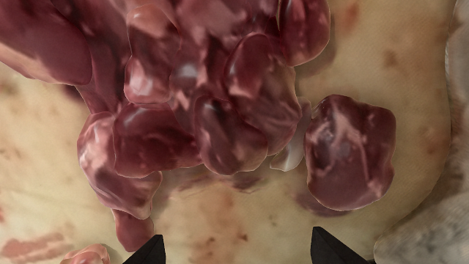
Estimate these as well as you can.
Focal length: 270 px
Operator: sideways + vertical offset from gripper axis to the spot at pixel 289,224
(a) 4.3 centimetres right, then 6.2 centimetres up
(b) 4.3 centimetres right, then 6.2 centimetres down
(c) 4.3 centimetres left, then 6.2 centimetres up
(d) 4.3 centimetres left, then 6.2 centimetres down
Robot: b
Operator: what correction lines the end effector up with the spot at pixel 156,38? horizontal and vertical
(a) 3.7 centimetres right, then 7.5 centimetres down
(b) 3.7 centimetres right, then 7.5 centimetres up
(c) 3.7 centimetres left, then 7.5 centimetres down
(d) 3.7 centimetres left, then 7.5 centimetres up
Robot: d
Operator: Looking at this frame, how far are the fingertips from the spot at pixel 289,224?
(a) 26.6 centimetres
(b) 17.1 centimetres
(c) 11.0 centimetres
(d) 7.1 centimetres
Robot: c
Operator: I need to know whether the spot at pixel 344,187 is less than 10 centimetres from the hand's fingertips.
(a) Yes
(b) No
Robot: a
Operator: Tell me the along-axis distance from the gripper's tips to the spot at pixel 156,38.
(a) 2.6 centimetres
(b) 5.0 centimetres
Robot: b
